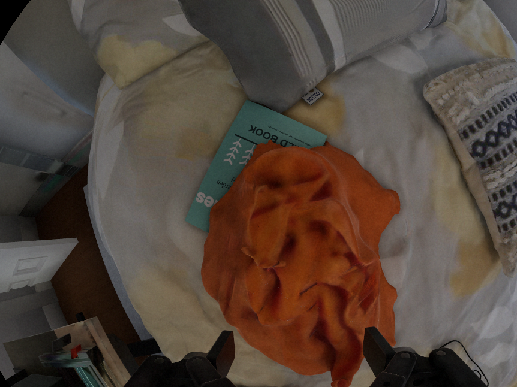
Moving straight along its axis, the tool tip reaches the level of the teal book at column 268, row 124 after 22.4 cm.
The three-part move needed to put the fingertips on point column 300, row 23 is 0.9 cm to the right, 38.0 cm up and 11.5 cm forward.
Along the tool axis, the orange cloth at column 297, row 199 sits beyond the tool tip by 11.8 cm.
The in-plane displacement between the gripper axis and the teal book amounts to 4.4 cm to the left and 24.3 cm up.
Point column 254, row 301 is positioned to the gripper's left.
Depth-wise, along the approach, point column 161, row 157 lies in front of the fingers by 23.5 cm.
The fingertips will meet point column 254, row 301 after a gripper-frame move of 5.2 cm to the left, 2.2 cm down and 12.5 cm forward.
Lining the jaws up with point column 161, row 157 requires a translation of 25.4 cm to the left and 19.6 cm up.
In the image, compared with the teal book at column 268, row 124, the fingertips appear lower.
